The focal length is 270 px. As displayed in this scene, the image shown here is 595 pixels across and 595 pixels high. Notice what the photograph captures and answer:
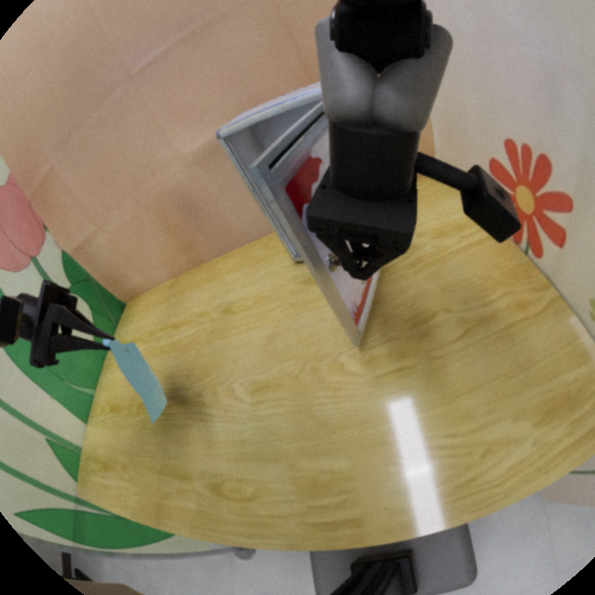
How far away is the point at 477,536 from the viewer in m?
0.50

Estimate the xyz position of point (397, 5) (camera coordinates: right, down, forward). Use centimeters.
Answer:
(4.8, -14.9, 7.4)

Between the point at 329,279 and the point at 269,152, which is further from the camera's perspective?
the point at 329,279

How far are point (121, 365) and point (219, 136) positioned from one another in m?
0.32

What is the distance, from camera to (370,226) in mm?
143

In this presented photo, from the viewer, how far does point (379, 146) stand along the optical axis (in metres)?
0.12

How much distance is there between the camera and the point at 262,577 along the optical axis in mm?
673

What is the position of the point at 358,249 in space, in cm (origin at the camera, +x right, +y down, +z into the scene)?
(5.7, -4.5, 24.8)

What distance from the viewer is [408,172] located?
0.464 ft

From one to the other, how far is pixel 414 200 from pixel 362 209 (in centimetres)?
3.6

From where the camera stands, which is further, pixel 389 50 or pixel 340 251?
pixel 340 251

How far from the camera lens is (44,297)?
0.729 feet

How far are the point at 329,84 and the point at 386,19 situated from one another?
0.05m

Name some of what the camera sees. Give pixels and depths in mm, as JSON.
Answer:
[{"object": "light blue sheet", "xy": [155, 407], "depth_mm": 287}]

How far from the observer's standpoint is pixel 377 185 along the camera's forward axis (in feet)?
0.47

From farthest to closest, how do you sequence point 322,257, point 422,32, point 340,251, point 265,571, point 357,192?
1. point 265,571
2. point 322,257
3. point 340,251
4. point 357,192
5. point 422,32

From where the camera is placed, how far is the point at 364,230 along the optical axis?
0.481 feet

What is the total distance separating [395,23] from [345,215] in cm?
11.6
